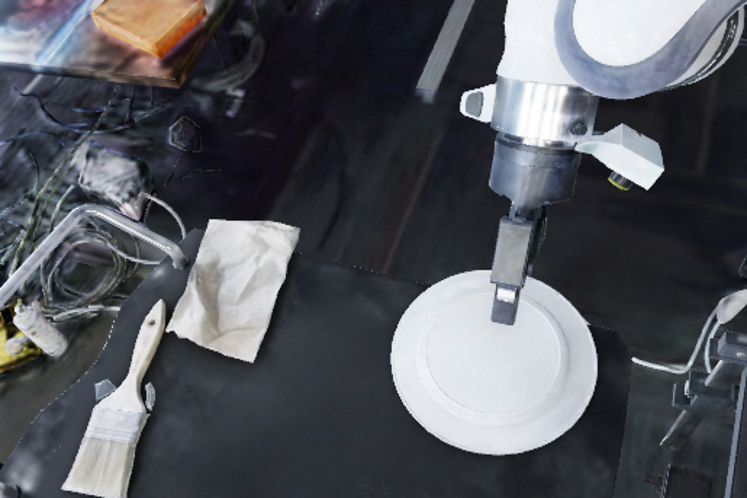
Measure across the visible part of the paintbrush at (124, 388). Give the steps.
Actual size ≈ 17.8 cm
Edges: (93, 494), (144, 321)
Size in pixels = √((144 - 93)² + (494 - 321)²) = 180 px
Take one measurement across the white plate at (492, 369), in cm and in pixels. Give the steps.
Actual size ≈ 19.0 cm
Edges: (391, 362), (597, 362)
Size in pixels = 597 - 391 = 206 px
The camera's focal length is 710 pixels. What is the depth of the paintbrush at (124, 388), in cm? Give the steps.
Distance = focal length · actual size / size in pixels = 710 · 17.8 / 180 = 70.2 cm
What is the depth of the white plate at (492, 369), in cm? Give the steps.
Distance = focal length · actual size / size in pixels = 710 · 19.0 / 206 = 65.5 cm
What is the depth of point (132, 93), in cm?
200.4
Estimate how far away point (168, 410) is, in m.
0.698
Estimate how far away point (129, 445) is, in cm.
67.0
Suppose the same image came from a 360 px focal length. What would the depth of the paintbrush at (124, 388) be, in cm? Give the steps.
Distance = focal length · actual size / size in pixels = 360 · 17.8 / 180 = 35.6 cm
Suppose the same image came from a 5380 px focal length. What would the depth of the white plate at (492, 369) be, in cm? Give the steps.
Distance = focal length · actual size / size in pixels = 5380 · 19.0 / 206 = 496.2 cm
